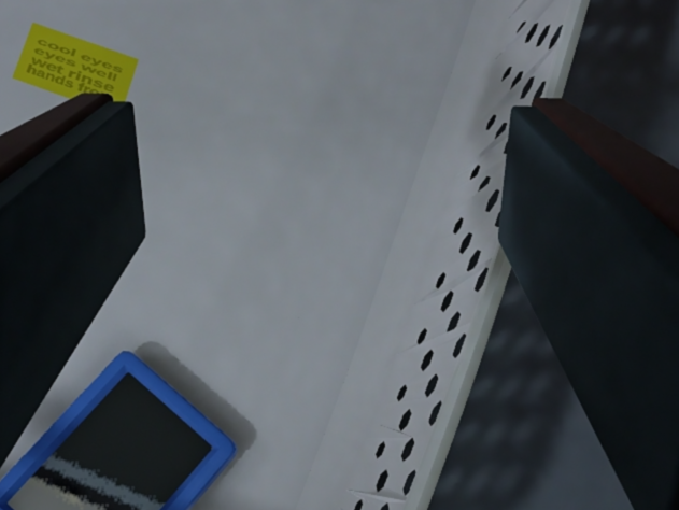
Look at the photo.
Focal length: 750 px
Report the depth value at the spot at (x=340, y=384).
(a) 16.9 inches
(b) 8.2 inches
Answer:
b
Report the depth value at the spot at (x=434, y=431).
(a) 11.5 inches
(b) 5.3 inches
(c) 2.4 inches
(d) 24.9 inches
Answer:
b
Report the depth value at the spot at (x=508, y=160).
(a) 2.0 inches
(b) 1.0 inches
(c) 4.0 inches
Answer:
c
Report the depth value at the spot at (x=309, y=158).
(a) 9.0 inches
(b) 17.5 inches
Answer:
a
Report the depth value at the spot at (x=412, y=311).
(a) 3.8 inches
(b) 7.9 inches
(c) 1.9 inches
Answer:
b
